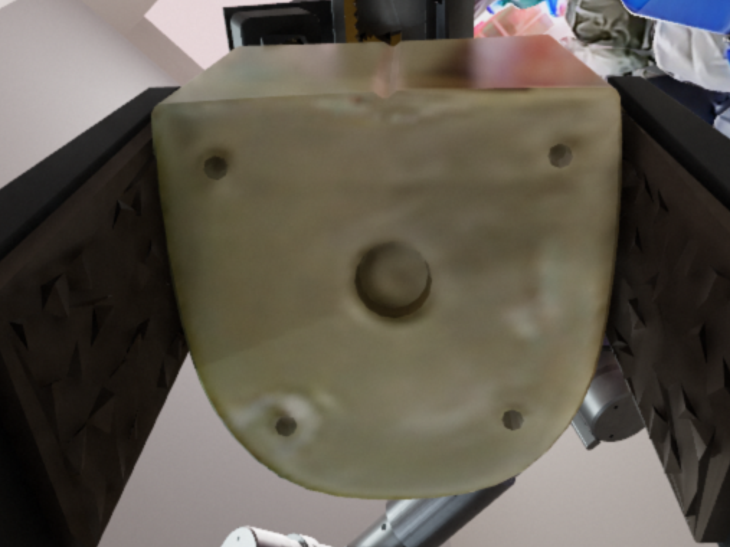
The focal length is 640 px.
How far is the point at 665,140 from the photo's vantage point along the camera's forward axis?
5.8 cm

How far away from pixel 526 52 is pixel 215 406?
2.22 inches

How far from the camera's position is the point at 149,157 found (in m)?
0.065

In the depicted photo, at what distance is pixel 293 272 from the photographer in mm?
70

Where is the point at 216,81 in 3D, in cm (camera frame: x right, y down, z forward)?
(-1.7, -2.2, 7.2)

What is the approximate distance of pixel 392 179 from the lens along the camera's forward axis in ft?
0.218

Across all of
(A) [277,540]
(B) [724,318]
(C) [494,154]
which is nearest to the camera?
(B) [724,318]

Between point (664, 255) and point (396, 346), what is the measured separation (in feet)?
0.101

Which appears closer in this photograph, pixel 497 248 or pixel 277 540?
pixel 497 248

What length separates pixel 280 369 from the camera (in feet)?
0.239

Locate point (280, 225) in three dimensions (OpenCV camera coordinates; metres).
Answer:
(-0.009, -0.005, 0.068)

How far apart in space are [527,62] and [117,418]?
57 millimetres

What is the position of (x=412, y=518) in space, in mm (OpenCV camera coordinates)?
(45, 229, 605)

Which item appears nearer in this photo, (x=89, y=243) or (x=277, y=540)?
(x=89, y=243)

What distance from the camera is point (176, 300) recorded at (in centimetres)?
7.0

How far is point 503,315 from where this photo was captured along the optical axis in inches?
2.72

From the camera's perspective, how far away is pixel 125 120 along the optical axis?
6.8 centimetres

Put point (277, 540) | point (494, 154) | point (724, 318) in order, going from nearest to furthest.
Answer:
point (724, 318) → point (494, 154) → point (277, 540)

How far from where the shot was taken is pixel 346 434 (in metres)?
0.075

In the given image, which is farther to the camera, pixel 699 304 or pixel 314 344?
pixel 314 344

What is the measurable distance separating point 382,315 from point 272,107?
0.99 inches

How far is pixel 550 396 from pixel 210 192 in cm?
4.3

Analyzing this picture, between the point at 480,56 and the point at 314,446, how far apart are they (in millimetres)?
51
